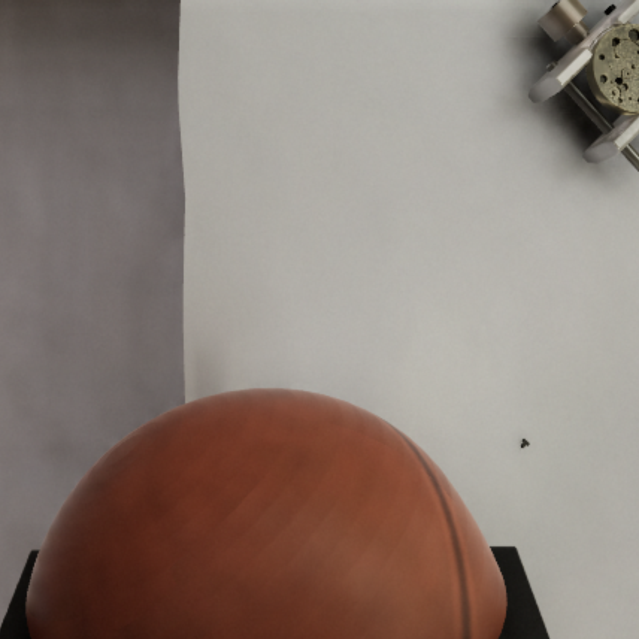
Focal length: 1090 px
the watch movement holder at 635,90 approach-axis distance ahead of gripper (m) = 0.071
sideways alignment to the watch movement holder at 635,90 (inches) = 2.6 to the right
